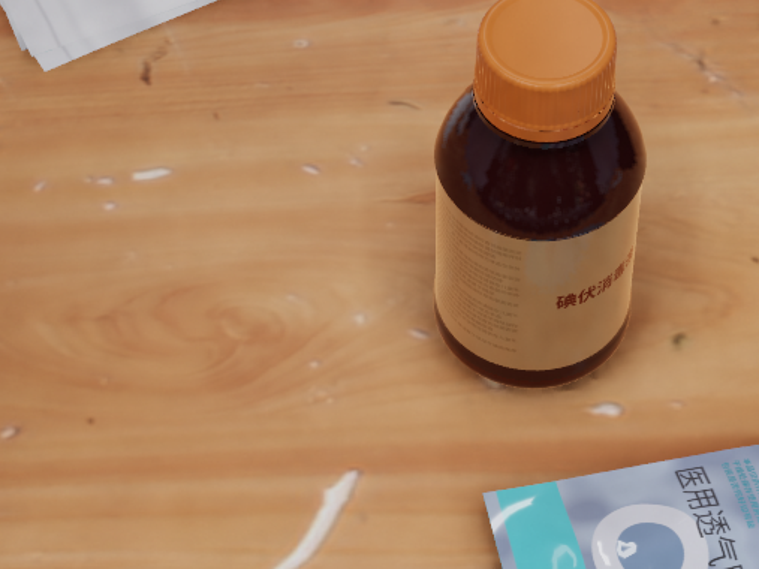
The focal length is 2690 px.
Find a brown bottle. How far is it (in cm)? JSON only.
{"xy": [575, 208], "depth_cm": 55.5}
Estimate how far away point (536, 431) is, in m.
0.60
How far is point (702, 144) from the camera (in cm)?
64.9
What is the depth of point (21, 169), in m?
0.65
